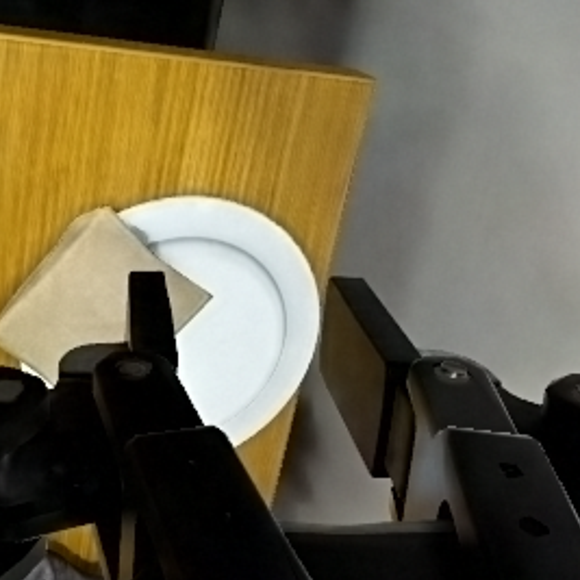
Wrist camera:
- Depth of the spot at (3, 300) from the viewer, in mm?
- Looks like 462 millimetres.
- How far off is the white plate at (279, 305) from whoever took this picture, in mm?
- I'd say 523 millimetres.
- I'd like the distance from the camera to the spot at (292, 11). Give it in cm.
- About 98.7 centimetres.
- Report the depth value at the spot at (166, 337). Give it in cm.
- Estimated at 13.7 centimetres.
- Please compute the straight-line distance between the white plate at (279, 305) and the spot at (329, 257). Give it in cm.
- It's about 4.4 centimetres.
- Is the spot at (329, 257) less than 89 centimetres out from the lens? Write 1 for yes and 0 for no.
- 1
